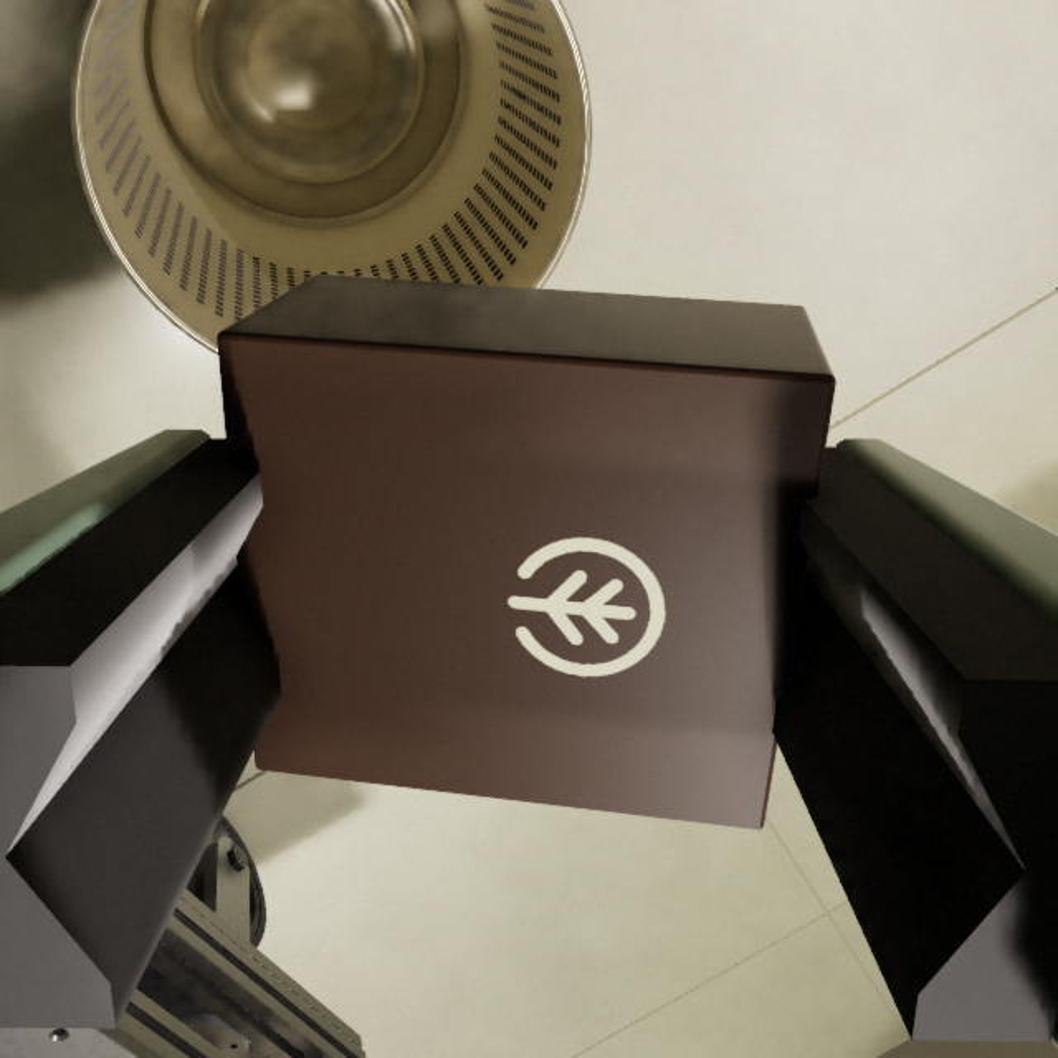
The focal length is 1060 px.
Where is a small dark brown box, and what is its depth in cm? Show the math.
Position in the image: (498, 476)
Edge pixels: (263, 506), (804, 571)
Apparent span = sqrt((804 - 263)^2 + (571 - 506)^2) = 545 px
Physical span: about 4.4 cm
Depth = focal length * physical span / apparent span = 1060 * 4.4 / 545 = 8.6 cm
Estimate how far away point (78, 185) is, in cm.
68.5
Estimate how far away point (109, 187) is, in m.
0.449
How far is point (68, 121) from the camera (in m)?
0.666
